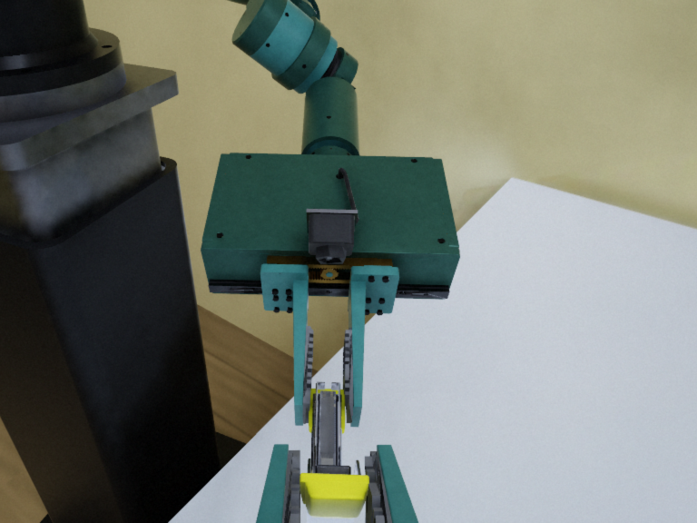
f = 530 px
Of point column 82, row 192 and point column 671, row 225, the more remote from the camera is point column 671, row 225.
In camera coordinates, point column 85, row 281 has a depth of 0.332 m.
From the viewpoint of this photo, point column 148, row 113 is 0.364 m away.
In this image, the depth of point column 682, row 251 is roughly 0.768 m.
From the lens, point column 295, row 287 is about 0.298 m away.
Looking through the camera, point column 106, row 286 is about 0.352 m away.
